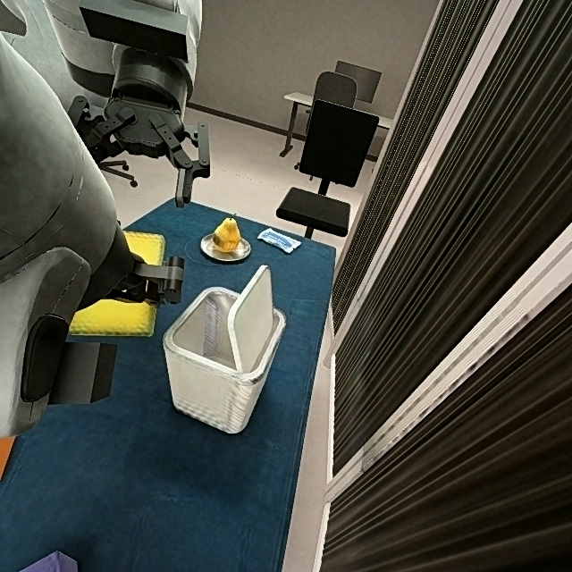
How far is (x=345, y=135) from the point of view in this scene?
1.741 metres

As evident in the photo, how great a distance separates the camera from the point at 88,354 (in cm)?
12.3

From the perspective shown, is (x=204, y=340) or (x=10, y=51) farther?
(x=204, y=340)

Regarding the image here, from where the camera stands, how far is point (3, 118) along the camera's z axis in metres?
0.068

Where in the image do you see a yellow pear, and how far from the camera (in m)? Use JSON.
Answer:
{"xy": [231, 239], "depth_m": 0.766}

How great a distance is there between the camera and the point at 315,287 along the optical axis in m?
0.783

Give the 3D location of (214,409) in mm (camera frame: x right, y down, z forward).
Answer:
(-103, 178, 408)

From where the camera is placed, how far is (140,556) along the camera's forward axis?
0.330m

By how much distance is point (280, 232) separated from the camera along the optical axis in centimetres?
97.1

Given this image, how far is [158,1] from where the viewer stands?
269 millimetres

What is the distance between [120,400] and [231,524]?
0.246m

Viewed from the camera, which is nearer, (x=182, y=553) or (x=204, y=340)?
(x=182, y=553)

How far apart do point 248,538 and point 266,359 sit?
226mm

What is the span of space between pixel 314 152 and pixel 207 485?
186.0 cm

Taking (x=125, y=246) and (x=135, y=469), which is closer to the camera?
(x=125, y=246)

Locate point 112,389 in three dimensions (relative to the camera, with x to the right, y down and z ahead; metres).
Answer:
(-0.284, 0.168, 0.464)

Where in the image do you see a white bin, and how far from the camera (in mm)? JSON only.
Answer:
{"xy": [226, 343], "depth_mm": 527}

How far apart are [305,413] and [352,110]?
174.4 cm

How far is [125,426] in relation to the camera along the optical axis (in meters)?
0.427
